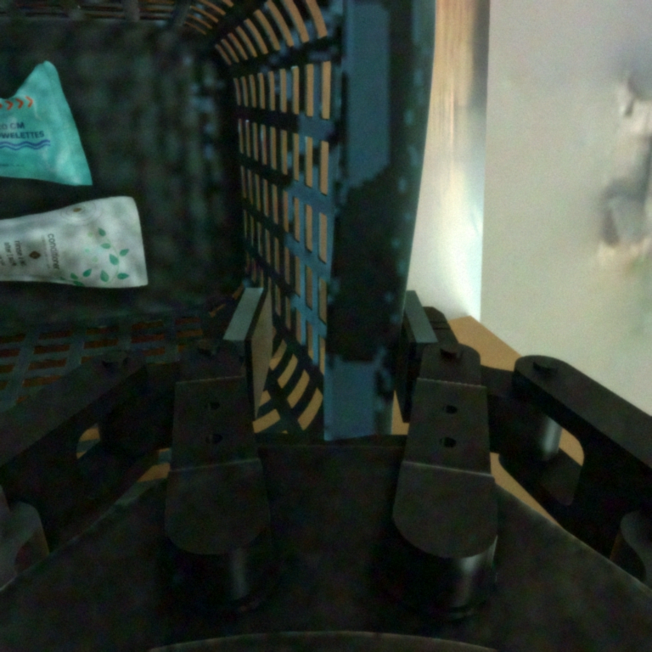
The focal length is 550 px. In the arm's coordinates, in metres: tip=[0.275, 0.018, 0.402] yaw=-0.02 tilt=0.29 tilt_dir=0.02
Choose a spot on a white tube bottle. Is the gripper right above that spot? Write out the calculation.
White tube bottle: at (44, 244)
Spot straight below the gripper: (214, 165)
Gap right in the image: about -0.133 m
Gap up in the image: about -0.049 m
Image right, in the arm's axes = (cos(yaw), sin(yaw)) = (cos(-0.02), sin(-0.02)) = (1.000, -0.020)
Image up, in the arm's axes = (-sin(yaw), cos(yaw)) = (0.020, 1.000)
Move = gap right * image right + gap up * image up = -0.133 * (1.000, -0.020) + (-0.049) * (0.020, 1.000) = (-0.134, -0.046) m
New position = tip + move = (0.275, 0.018) + (-0.134, -0.046) = (0.141, -0.028) m
Distance to move = sqrt((-0.134)^2 + (-0.046)^2) = 0.142 m
Lined up (within 0.02 m)? 0.142 >= 0.02, so no
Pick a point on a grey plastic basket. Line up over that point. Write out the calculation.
Grey plastic basket: at (179, 80)
Spot straight below the gripper: (214, 165)
Gap right in the image: about -0.022 m
Gap up in the image: about 0.066 m
Image right, in the arm's axes = (cos(yaw), sin(yaw)) = (cos(-0.02), sin(-0.02)) = (1.000, -0.020)
Image up, in the arm's axes = (-sin(yaw), cos(yaw)) = (0.020, 1.000)
Move = gap right * image right + gap up * image up = -0.022 * (1.000, -0.020) + 0.066 * (0.020, 1.000) = (-0.021, 0.066) m
New position = tip + move = (0.275, 0.018) + (-0.021, 0.066) = (0.254, 0.084) m
Distance to move = sqrt((-0.021)^2 + 0.066^2) = 0.069 m
Lined up to begin with (within 0.02 m)? 0.069 >= 0.02, so no
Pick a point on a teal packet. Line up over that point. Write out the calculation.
Teal packet: at (25, 142)
Spot straight below the gripper: (214, 165)
Gap right in the image: about -0.132 m
Gap up in the image: about 0.024 m
Image right, in the arm's axes = (cos(yaw), sin(yaw)) = (cos(-0.02), sin(-0.02)) = (1.000, -0.020)
Image up, in the arm's axes = (-sin(yaw), cos(yaw)) = (0.020, 1.000)
Move = gap right * image right + gap up * image up = -0.132 * (1.000, -0.020) + 0.024 * (0.020, 1.000) = (-0.132, 0.027) m
New position = tip + move = (0.275, 0.018) + (-0.132, 0.027) = (0.143, 0.045) m
Distance to move = sqrt((-0.132)^2 + 0.027^2) = 0.135 m
Lined up to begin with (within 0.02 m)? 0.135 >= 0.02, so no
